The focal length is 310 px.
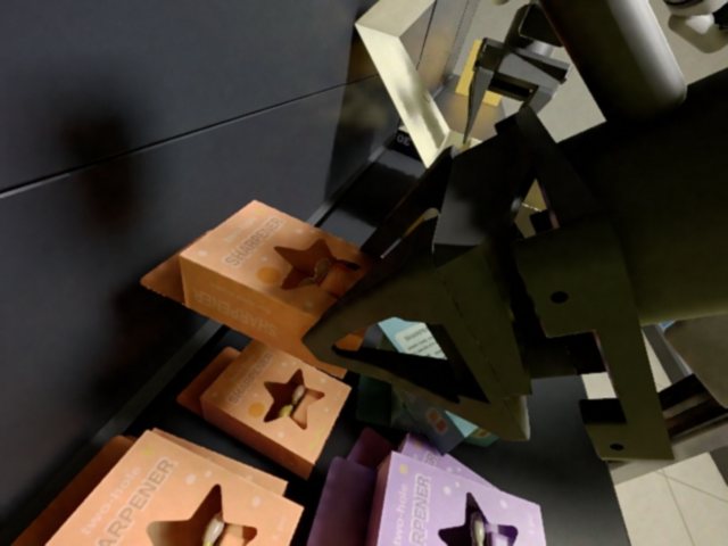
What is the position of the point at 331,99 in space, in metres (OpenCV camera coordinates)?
(-0.033, -0.175, 0.309)

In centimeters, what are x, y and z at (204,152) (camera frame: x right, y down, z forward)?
(-8.9, -6.7, 17.0)

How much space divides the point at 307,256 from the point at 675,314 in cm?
14.0

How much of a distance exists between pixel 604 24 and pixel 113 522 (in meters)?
0.202

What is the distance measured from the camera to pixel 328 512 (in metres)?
0.152

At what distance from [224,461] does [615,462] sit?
99.2 cm

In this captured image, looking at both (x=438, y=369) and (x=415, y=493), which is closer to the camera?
(x=438, y=369)

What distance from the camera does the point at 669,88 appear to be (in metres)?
0.064

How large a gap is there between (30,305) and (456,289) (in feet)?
0.511

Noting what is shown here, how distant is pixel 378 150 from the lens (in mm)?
645

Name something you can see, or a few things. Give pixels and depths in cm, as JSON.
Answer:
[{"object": "orange small box", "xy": [269, 278], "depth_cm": 11.9}]

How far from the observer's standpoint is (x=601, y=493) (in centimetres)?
22.5

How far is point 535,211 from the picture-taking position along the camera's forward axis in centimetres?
33.4

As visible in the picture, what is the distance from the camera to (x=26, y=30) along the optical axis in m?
0.087

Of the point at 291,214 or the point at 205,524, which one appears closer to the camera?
the point at 205,524

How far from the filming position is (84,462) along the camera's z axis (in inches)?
6.65

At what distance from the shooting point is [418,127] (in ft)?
1.199

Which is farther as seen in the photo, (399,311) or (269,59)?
(269,59)
